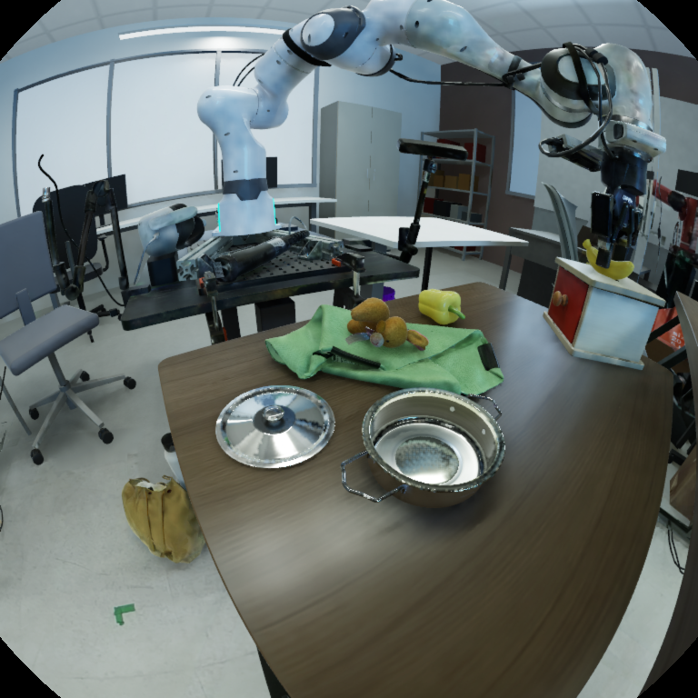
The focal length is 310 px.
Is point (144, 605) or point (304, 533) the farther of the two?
point (144, 605)

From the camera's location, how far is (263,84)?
484 mm

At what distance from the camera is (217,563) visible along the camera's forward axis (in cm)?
13.6

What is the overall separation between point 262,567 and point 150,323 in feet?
1.393

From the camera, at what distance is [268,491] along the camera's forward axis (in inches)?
7.34

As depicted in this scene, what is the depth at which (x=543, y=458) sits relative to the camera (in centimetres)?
20.9

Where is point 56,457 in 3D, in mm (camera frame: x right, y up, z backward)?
(-1264, -470, -867)

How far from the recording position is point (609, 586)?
104 millimetres

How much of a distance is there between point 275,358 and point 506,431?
0.778 ft

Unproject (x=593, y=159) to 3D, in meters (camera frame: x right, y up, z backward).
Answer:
(0.382, 0.296, -0.315)

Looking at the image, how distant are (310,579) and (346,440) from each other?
112mm

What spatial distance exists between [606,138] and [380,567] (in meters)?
0.535

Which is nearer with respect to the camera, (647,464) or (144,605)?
(647,464)

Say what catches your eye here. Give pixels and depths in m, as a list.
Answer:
- yellow pepper [437, 303]: 0.405 m
- orange plush toy [391, 335]: 0.310 m
- yellow banana [617, 270]: 0.319 m
- wooden box [585, 304]: 0.330 m
- steel pot lid [262, 421]: 0.239 m

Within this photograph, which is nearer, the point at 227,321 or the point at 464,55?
the point at 464,55

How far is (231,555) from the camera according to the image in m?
0.142

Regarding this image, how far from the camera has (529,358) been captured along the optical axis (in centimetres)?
34.9

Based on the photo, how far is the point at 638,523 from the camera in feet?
0.446
